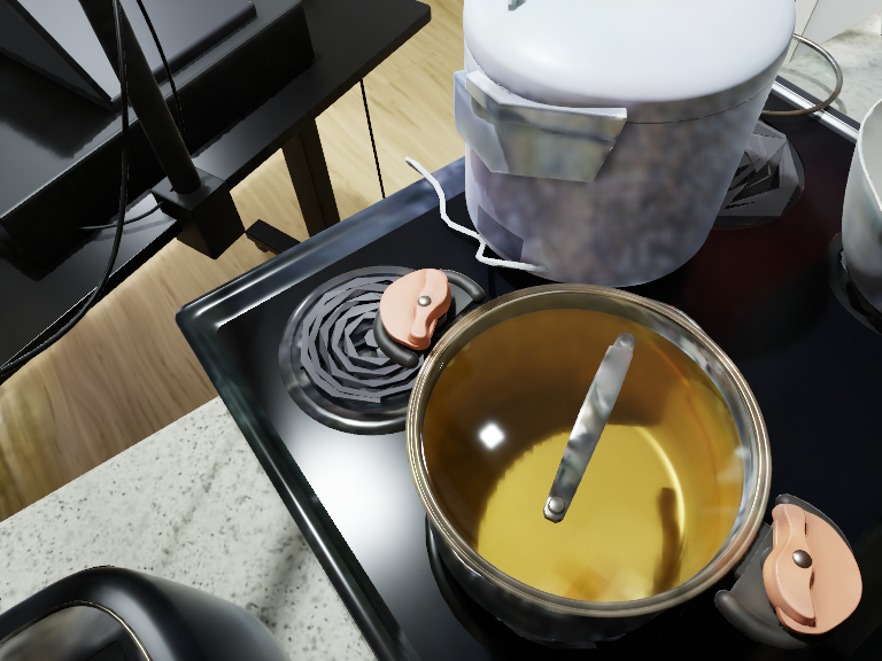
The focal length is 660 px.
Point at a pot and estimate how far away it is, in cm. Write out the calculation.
Position in the image: (783, 565)
Edges: (754, 640), (835, 525)
Apparent size = sqrt((835 - 754)**2 + (640 - 525)**2) = 141 px
True size ~ 8.0 cm
Depth = focal length * true size / apparent size = 660 * 8.0 / 141 = 37.4 cm
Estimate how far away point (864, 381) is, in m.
0.593
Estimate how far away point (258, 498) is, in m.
0.600
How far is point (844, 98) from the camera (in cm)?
87.2
